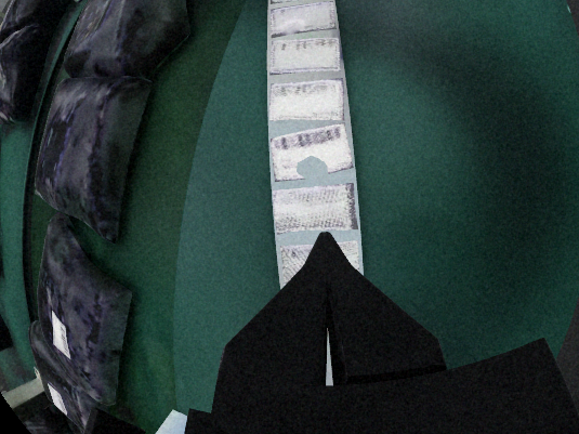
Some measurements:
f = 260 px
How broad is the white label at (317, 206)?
0.030 m
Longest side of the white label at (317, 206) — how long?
0.058 m
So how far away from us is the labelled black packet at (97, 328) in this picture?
0.172 m
